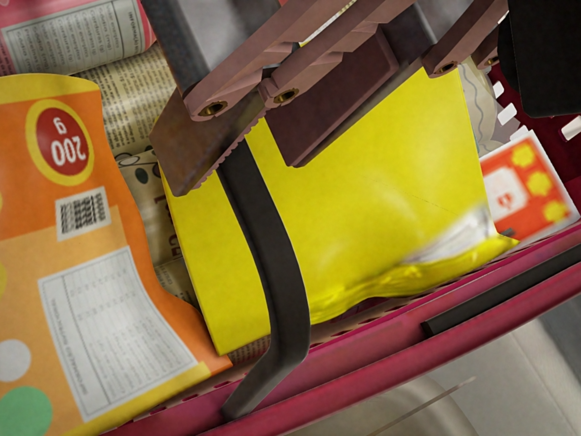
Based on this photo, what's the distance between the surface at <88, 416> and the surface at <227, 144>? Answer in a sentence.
The real-world distance between the surface at <88, 416> and the surface at <227, 144> is approximately 211mm.
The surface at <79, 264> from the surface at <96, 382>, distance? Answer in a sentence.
distance from the surface at <79, 264> to the surface at <96, 382> is roughly 55mm
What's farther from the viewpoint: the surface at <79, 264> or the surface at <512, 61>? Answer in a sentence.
Between the surface at <79, 264> and the surface at <512, 61>, the more distant from the lens is the surface at <79, 264>.
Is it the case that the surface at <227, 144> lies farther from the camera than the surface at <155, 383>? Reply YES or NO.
NO
